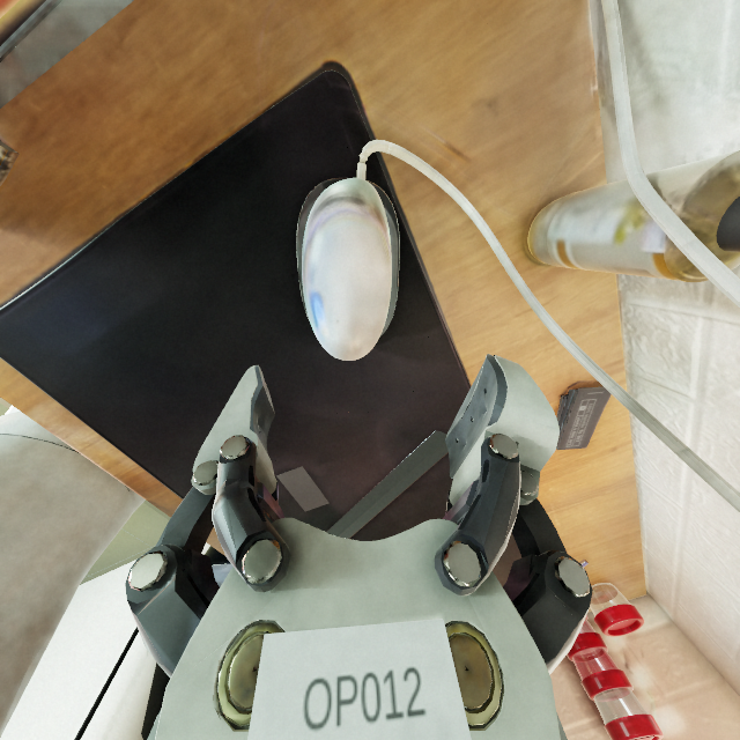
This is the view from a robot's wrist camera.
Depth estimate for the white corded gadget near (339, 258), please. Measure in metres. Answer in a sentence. The camera is separated from the white corded gadget near (339, 258) by 0.124 meters.
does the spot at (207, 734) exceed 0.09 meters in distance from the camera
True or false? False.
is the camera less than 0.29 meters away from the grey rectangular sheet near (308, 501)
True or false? False.
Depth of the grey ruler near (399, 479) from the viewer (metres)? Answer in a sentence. From the viewpoint of this photo, the grey ruler near (399, 479) is 0.350 meters away.
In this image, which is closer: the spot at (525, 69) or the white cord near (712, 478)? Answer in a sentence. Comparing the spot at (525, 69) with the white cord near (712, 478), the nearer to the camera is the white cord near (712, 478).
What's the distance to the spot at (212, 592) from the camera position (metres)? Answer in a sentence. The z-distance from the camera to the spot at (212, 592) is 0.067 meters.
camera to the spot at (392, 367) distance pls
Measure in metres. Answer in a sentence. Looking through the camera, the spot at (392, 367) is about 0.281 meters away.
